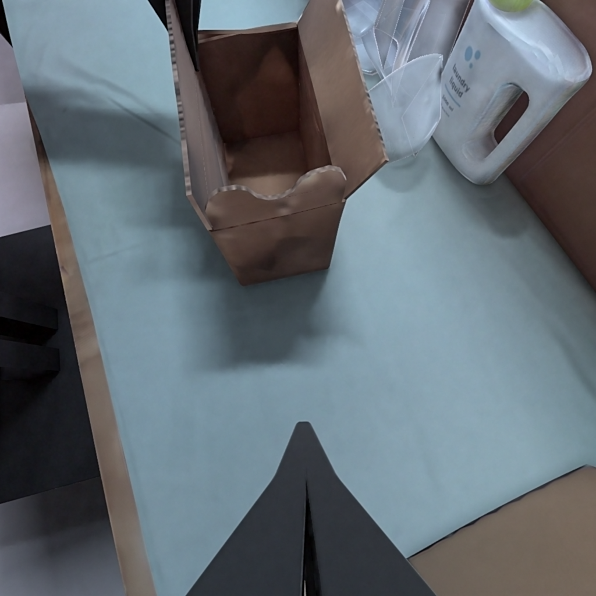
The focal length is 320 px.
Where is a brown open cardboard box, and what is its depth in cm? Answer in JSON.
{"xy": [260, 163], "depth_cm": 43.0}
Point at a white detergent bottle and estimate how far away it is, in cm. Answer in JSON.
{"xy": [552, 69], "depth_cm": 28.1}
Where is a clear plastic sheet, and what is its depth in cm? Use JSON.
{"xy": [403, 25], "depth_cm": 43.5}
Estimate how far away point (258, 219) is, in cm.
25.4
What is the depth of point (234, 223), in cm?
25.2
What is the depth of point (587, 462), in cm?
32.7
